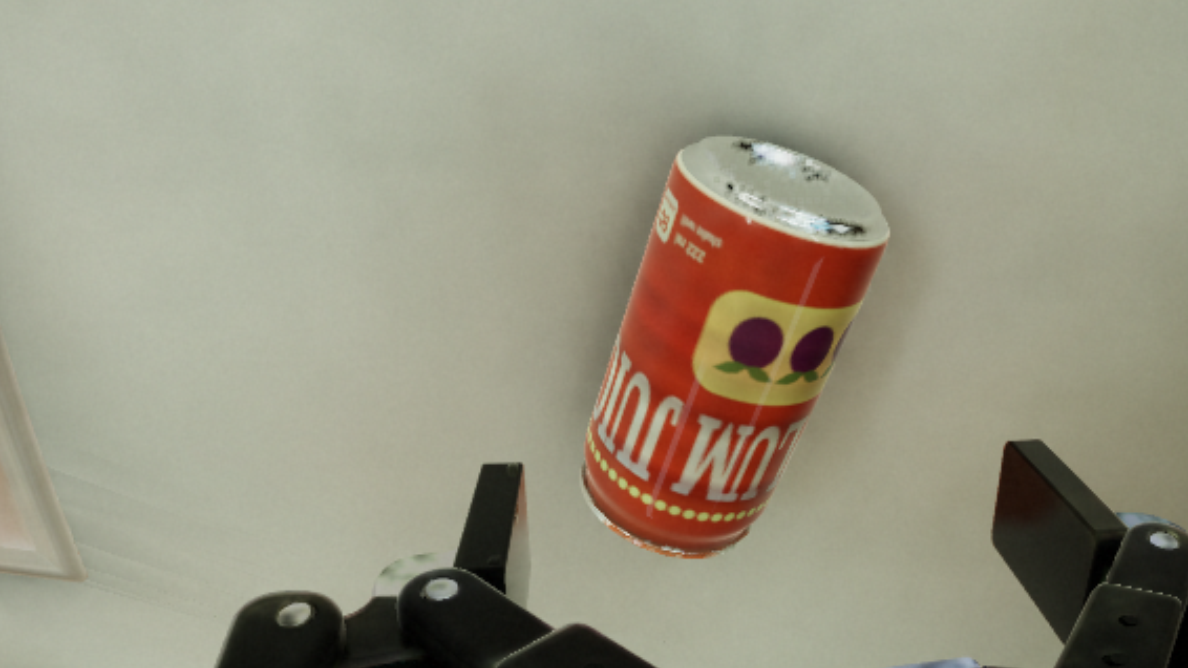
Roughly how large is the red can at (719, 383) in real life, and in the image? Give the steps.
Physical size ~ 11.4 cm
Endpoints: (663, 554), (797, 151)
Size in pixels = sqrt((797 - 663)**2 + (554 - 151)**2) = 425 px
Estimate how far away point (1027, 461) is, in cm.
14.6
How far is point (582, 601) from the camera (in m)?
0.340
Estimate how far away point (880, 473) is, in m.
0.310
